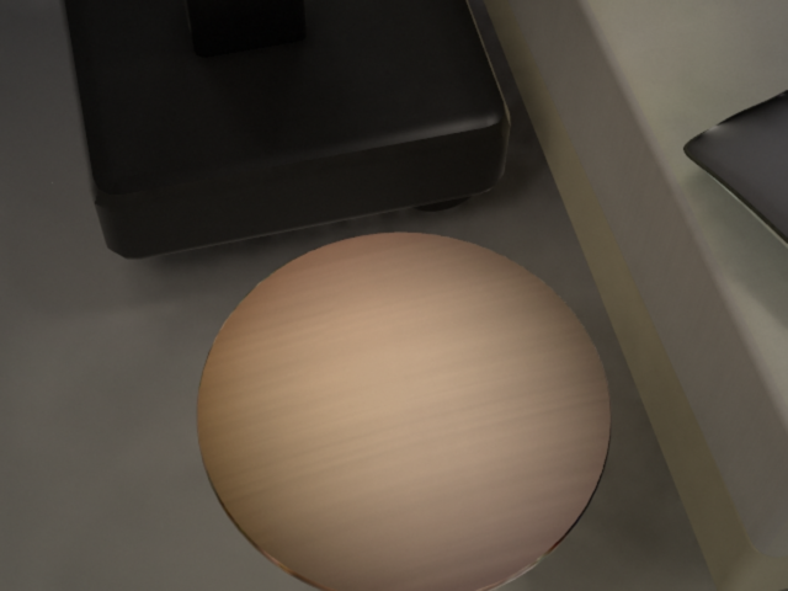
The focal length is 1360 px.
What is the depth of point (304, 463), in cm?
143.6
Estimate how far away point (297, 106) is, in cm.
189.5
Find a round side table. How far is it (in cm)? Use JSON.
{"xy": [387, 453], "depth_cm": 144.3}
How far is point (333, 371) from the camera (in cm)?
149.5
